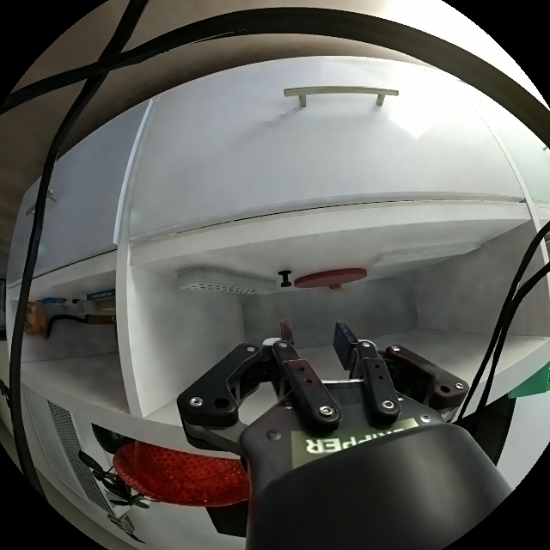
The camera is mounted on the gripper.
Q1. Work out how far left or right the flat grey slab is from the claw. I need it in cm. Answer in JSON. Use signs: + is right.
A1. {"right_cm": 17.0}

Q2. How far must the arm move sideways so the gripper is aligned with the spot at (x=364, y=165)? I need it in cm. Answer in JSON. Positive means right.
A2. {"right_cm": 5.6}

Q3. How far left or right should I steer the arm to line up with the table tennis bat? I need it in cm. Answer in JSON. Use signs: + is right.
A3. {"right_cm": 7.0}

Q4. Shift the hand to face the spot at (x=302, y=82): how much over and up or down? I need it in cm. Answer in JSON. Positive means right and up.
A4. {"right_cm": 0.7, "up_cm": 28.3}

